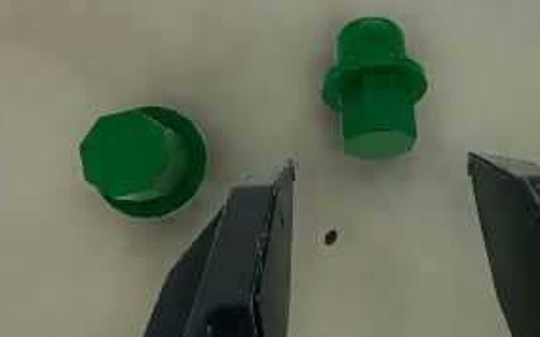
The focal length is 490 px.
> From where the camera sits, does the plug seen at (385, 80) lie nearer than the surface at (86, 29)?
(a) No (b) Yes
b
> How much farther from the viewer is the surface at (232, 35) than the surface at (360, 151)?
1 in.
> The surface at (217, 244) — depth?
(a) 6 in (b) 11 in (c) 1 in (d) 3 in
d
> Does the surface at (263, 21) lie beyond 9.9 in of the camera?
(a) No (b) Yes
a
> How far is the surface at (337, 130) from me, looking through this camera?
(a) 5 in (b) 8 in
a
